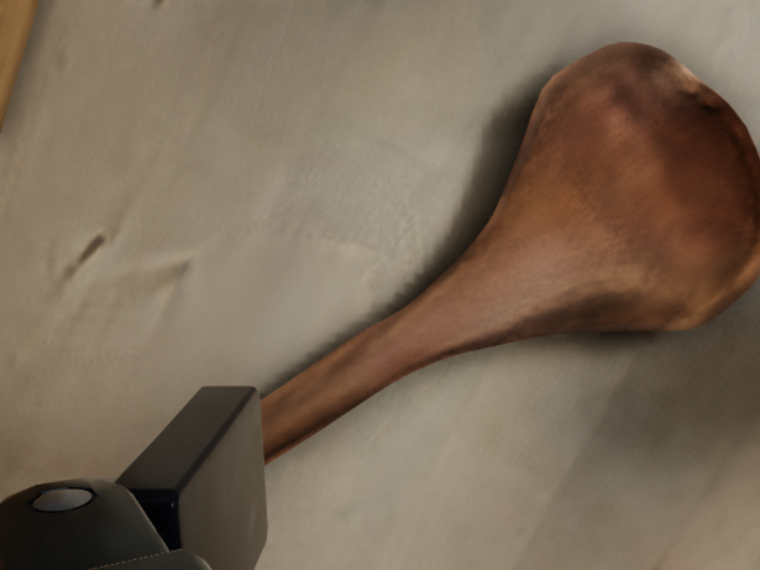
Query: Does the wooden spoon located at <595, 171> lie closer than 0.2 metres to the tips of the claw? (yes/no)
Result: yes
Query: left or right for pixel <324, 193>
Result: That's left.
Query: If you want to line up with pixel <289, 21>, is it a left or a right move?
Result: My answer: left.
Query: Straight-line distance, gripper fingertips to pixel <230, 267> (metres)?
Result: About 0.151 metres straight-line.
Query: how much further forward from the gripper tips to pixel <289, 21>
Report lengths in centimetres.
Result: Approximately 13.7 centimetres.
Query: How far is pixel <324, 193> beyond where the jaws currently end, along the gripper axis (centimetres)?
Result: Approx. 13.4 centimetres.
